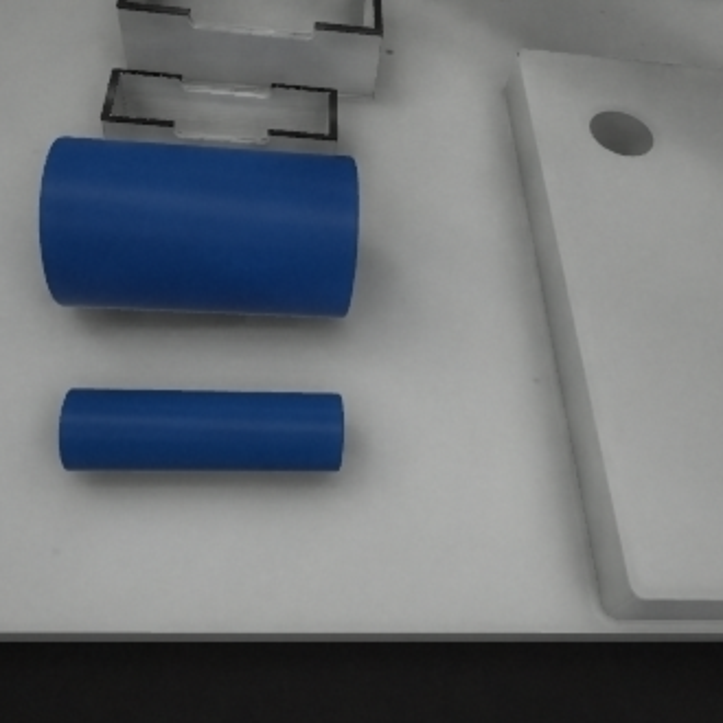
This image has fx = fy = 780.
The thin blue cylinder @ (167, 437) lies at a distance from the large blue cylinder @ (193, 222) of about 3.9 centimeters.
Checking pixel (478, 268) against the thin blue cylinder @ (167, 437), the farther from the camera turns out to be pixel (478, 268).
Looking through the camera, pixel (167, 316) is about 16.7 centimeters away.
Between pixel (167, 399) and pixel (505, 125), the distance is 12.8 centimeters.
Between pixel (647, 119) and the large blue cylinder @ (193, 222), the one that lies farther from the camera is pixel (647, 119).
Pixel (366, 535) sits 14.6 centimeters from the camera.
